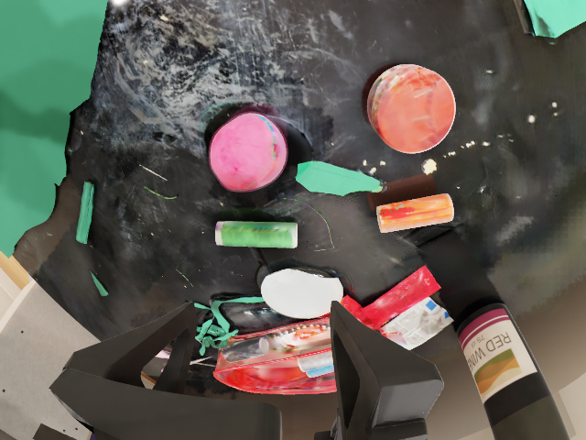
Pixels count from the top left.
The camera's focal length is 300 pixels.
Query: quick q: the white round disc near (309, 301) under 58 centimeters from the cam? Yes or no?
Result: Yes.
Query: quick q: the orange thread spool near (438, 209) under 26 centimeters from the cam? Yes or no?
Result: Yes.
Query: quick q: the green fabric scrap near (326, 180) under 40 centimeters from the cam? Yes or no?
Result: Yes.
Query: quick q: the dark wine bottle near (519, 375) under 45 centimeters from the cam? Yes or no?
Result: Yes.
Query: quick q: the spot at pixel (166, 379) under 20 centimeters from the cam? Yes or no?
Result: Yes.
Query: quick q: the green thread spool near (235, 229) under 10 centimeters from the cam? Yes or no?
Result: No.
